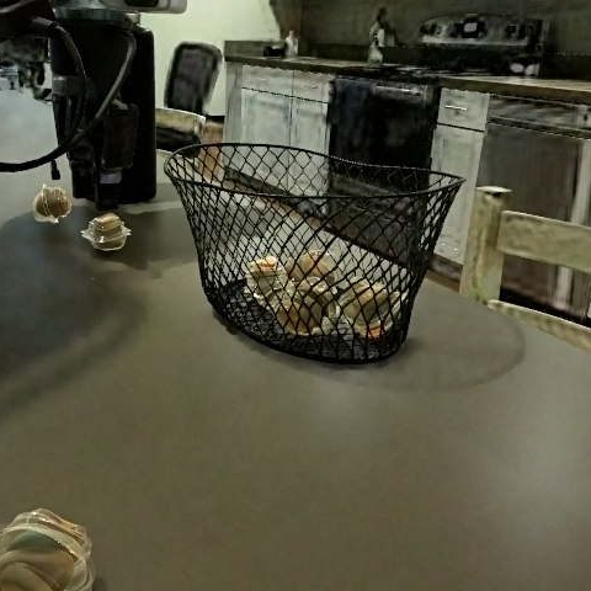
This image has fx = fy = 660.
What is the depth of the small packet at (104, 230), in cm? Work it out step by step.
True span: about 3.5 cm
Edge pixels: (93, 220), (121, 246)
Span in pixels = sqrt((121 - 93)^2 + (246 - 220)^2) = 38 px
Distance = focal length * true span / span in pixels = 660 * 3.5 / 38 = 60.8 cm
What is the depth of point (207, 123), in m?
1.273
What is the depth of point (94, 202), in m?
0.782
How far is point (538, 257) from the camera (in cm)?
68.6
